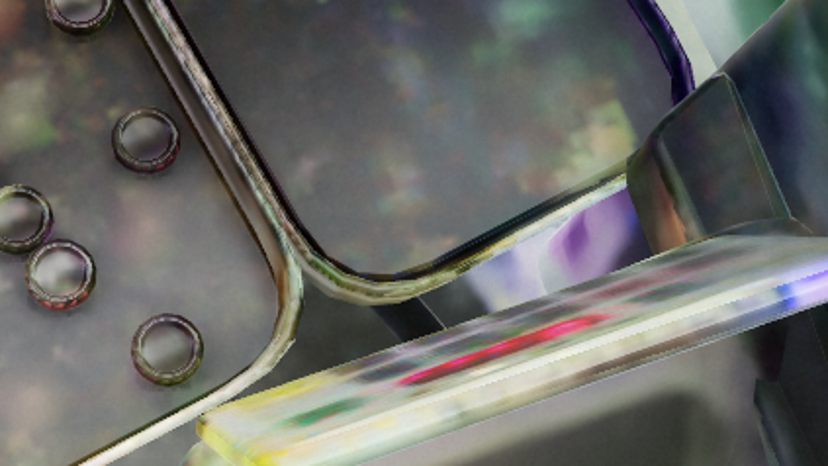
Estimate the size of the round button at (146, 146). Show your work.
Physical size: about 1.4 cm
Edges: (146, 105), (146, 174)
Size in pixels = 174 - 105 = 69 px
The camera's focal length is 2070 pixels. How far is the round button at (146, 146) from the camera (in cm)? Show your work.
Distance = focal length * physical size / size in pixels = 2070 * 1.4 / 69 = 42.0 cm
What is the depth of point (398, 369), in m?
0.317
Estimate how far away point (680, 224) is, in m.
0.374
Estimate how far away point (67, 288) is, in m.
0.398
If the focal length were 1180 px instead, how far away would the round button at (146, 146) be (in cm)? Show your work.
Distance = focal length * physical size / size in pixels = 1180 * 1.4 / 69 = 23.9 cm
